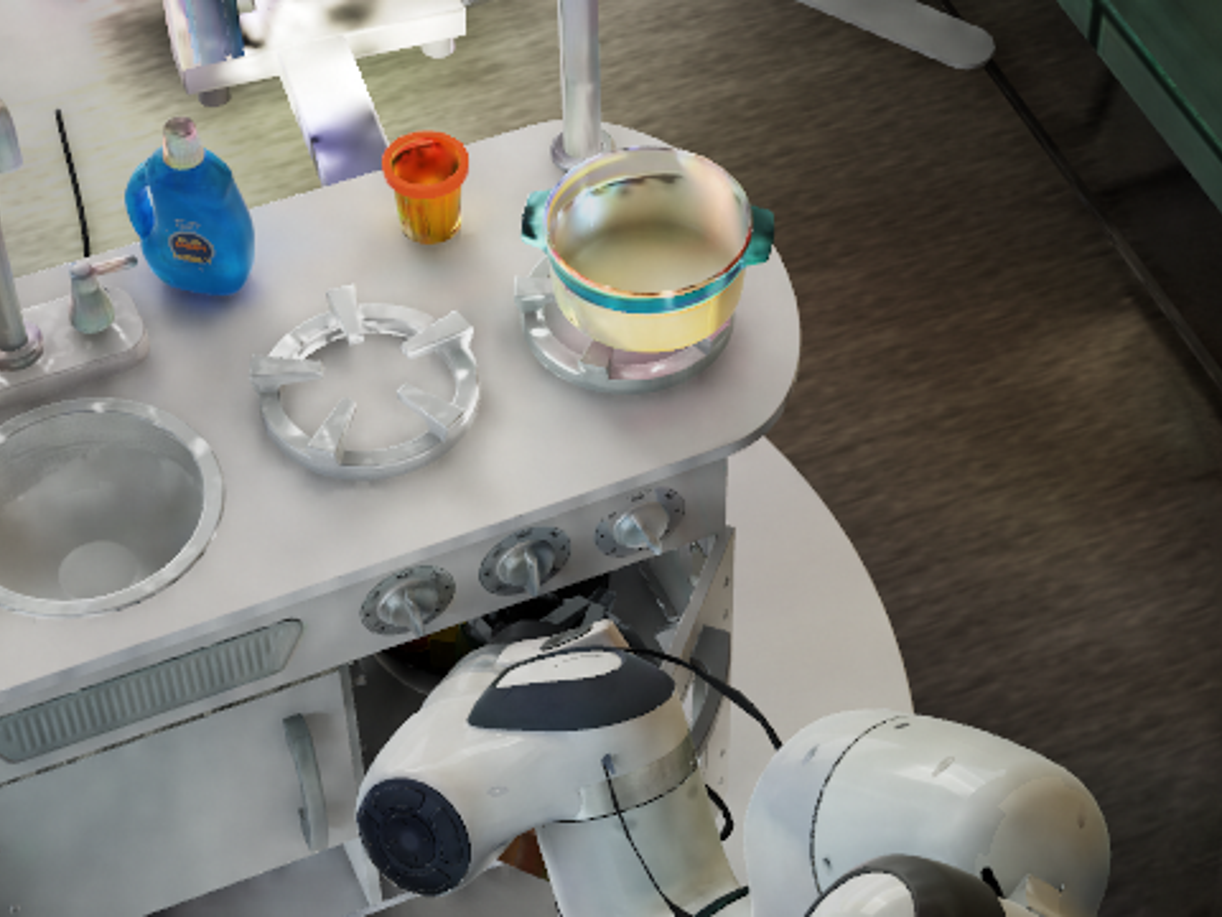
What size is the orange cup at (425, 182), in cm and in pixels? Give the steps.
Actual size ≈ 7.1 cm
Edge pixels: (425, 130), (425, 243)
Apparent size = 243 − 130 = 113 px
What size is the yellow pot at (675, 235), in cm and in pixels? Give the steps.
Actual size ≈ 13.2 cm
Edge pixels: (555, 298), (745, 193)
Apparent size = √((745 − 555)² + (298 − 193)²) = 217 px
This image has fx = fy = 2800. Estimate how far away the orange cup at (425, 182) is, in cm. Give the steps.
Distance = focal length × actual size ÷ apparent size = 2800 × 7.1 ÷ 113 = 175.9 cm
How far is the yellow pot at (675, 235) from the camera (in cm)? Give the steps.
Distance = focal length × actual size ÷ apparent size = 2800 × 13.2 ÷ 217 = 170.3 cm
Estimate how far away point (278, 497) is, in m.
1.639
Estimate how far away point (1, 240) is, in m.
1.621
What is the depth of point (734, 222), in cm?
170.8
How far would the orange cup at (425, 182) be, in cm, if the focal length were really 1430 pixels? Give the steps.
Distance = focal length × actual size ÷ apparent size = 1430 × 7.1 ÷ 113 = 89.8 cm
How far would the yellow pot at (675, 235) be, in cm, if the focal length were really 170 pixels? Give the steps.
Distance = focal length × actual size ÷ apparent size = 170 × 13.2 ÷ 217 = 10.3 cm
